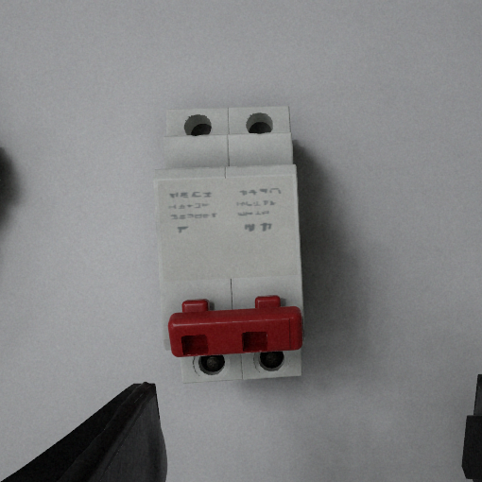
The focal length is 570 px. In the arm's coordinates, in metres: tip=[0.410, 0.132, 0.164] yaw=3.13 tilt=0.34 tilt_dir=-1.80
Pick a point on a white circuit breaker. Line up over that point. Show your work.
White circuit breaker: at (244, 154)
Going straight down, the gripper lands at: (297, 344)
Gap right in the image ≈ -0.017 m
Gap up in the image ≈ 0.059 m
Image right, in the arm's axes = (cos(yaw), sin(yaw)) = (cos(3.13), sin(3.13)) = (-1.000, 0.012)
Image up, in the arm's axes = (-sin(yaw), cos(yaw)) = (-0.012, -1.000)
Move = gap right × image right + gap up × image up = -0.017 × (-1.000, 0.012) + 0.059 × (-0.012, -1.000) = (0.016, -0.059) m
New position = tip + move = (0.410, 0.132) + (0.016, -0.059) = (0.426, 0.073) m
Length of the move = √(0.016² + (-0.059)²) = 0.061 m
Lined up to begin with (within 0.02 m)? 0.061 ≥ 0.02, so no
